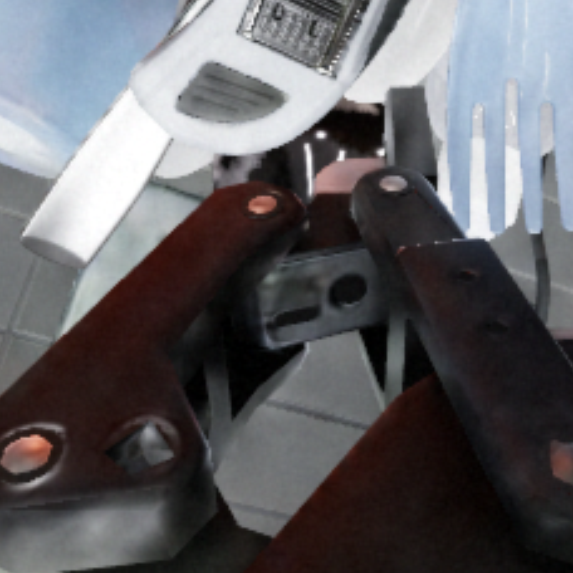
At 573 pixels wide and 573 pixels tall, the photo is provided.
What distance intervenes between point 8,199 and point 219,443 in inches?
12.38

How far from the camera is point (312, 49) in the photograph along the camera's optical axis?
0.156 meters

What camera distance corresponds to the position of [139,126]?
0.197 m

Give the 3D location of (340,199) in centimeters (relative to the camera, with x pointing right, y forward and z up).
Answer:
(0.8, 12.7, 1.3)

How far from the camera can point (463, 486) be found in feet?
0.259

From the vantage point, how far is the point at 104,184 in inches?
8.08

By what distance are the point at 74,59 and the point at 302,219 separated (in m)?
0.214

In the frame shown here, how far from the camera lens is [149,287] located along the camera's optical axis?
0.101 meters

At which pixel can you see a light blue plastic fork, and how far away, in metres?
(511, 36), 0.158 metres

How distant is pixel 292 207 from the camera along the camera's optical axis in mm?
115

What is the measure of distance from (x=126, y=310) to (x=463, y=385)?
0.127 ft

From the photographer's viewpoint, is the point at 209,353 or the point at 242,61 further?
the point at 242,61

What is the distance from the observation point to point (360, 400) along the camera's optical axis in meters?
0.429

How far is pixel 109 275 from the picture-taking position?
1.321 feet

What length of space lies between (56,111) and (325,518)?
0.823ft

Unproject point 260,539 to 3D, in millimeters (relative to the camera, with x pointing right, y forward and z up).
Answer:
(-2, 83, -23)

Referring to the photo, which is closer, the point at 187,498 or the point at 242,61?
the point at 187,498

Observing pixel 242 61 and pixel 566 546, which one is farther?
pixel 242 61
